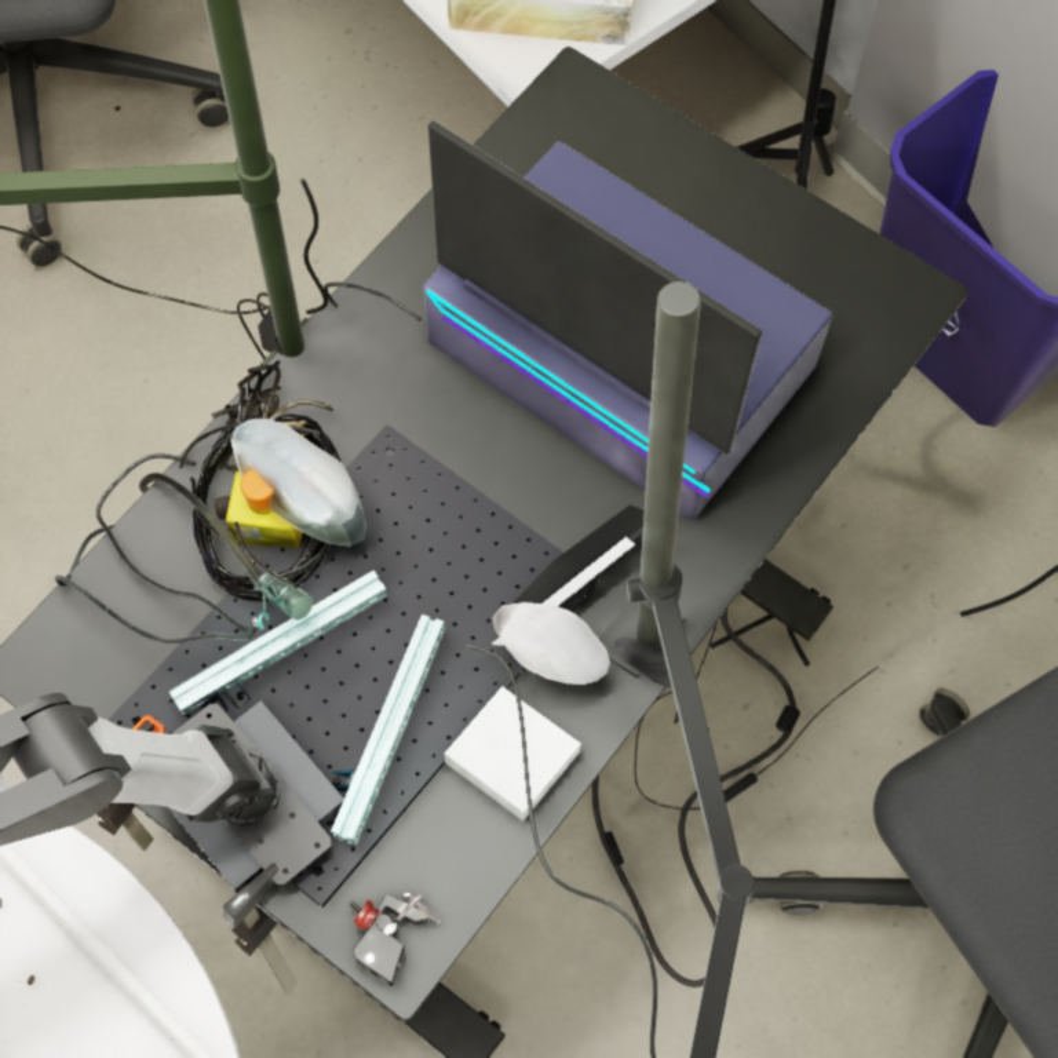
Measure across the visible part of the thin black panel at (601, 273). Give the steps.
Physical span: about 27.5 cm
Edges: (515, 402), (652, 199)
Apparent span = sqrt((652 - 515)^2 + (402 - 199)^2) = 245 px
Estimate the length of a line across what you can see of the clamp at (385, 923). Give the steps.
Physical span: about 8.6 cm
Edges: (357, 962), (410, 892)
Apparent span = sqrt((410 - 357)^2 + (962 - 892)^2) = 88 px
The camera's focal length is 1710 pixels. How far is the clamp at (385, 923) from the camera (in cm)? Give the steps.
Distance from the camera = focal length * physical span / apparent span = 1710 * 8.6 / 88 = 167.1 cm
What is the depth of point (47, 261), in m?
2.962
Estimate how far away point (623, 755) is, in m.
2.621
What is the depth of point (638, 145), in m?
2.098
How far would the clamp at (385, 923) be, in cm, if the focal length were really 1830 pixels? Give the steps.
Distance from the camera = focal length * physical span / apparent span = 1830 * 8.6 / 88 = 178.8 cm
